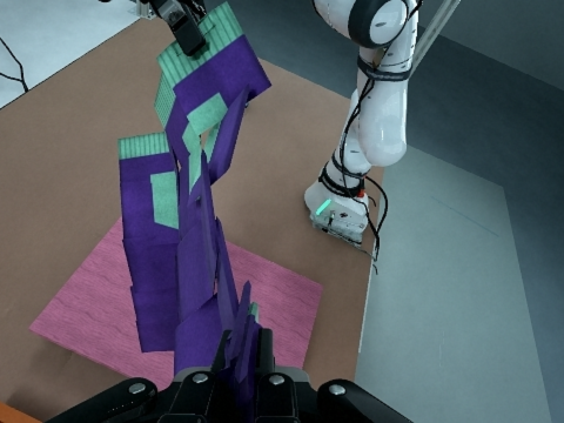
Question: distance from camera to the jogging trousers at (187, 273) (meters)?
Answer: ~0.319 meters.

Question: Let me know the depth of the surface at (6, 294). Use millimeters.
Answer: ~722 millimeters.

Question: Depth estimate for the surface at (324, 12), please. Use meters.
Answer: ~0.638 meters.

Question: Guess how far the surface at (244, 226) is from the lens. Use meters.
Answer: ~1.019 meters.

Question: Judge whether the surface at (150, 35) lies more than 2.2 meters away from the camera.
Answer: No.

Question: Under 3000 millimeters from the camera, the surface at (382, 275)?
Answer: Yes.

